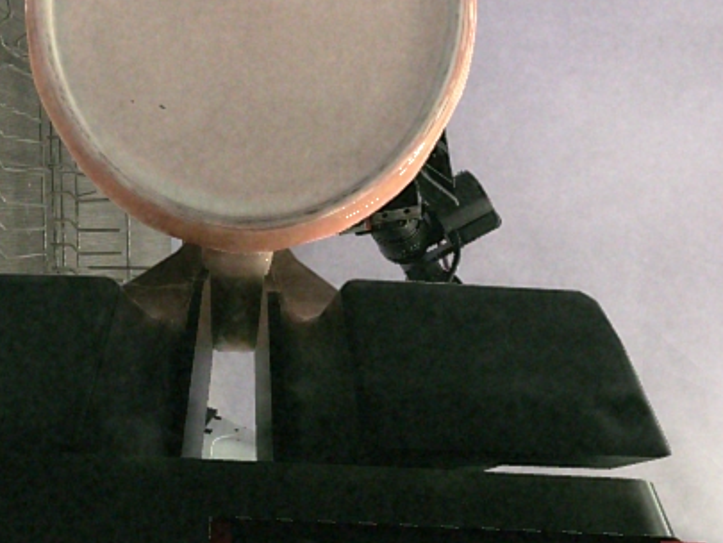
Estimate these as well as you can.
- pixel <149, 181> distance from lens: 0.072 meters
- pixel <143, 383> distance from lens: 0.044 meters
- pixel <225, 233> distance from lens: 0.078 meters
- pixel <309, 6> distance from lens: 0.073 meters
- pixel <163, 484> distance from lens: 0.025 meters
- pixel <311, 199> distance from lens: 0.080 meters
